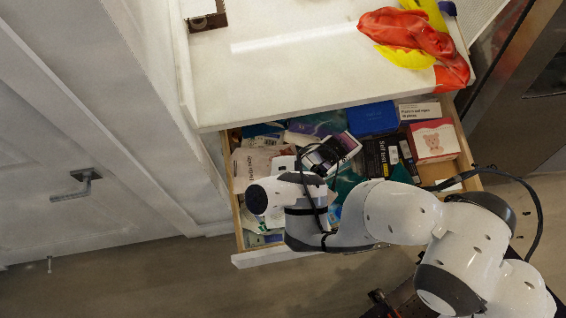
Prompt: Which is farther from the spot the photo was taken from, point [166, 185] or point [565, 261]?
a: point [565, 261]
b: point [166, 185]
Response: a

Prompt: Checking: how far is point [278, 60] from my camera right now?
a: 0.5 metres
b: 1.5 metres
c: 1.0 metres
d: 0.7 metres
Response: b

Prompt: Which of these two is further from the camera: point [531, 223], point [164, 63]?
a: point [164, 63]
b: point [531, 223]
Response: b

Prompt: Could you estimate how far point [144, 50] is from the camera?
a: 0.3 metres
b: 1.0 metres
c: 2.0 metres
d: 0.5 metres
Response: b

Prompt: Range to point [86, 163]?
a: 2.3 metres
b: 1.3 metres
c: 0.8 metres
Response: b

Prompt: Please estimate how far point [164, 63] lies from point [278, 60].
a: 3.3 metres
b: 1.7 metres
c: 0.4 metres
d: 0.8 metres
Response: c

